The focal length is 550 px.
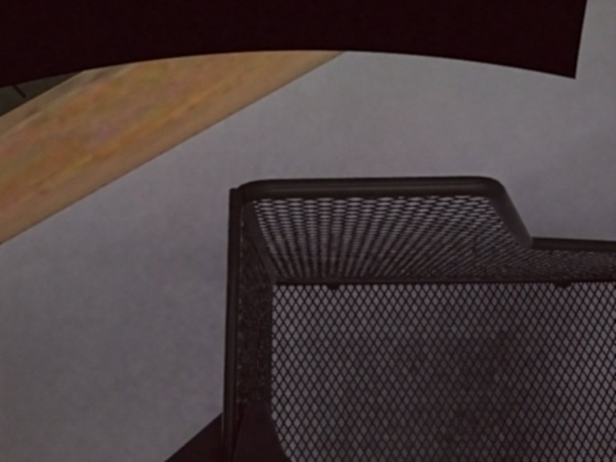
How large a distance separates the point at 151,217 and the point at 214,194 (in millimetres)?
38

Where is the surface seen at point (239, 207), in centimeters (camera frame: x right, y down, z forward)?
(-1.3, -0.5, 10.6)

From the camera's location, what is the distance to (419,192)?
105 mm

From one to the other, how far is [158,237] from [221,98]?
0.340 feet

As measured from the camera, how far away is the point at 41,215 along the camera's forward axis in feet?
1.125

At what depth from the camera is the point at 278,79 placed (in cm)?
35.8

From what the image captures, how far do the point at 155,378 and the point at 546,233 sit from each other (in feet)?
0.754

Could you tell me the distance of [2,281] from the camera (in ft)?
1.012

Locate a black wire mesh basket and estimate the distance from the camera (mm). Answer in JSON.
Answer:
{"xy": [256, 368], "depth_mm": 156}

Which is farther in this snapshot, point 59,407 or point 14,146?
point 14,146

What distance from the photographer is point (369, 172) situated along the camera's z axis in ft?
1.041

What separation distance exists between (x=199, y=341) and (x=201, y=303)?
2.0cm

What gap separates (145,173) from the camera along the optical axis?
12.57 inches

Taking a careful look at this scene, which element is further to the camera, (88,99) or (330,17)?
(88,99)

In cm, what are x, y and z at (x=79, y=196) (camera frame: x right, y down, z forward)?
(-14.3, -2.2, 34.5)

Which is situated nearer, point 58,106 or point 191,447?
point 191,447

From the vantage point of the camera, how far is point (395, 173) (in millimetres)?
317

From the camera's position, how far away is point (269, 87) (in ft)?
1.172
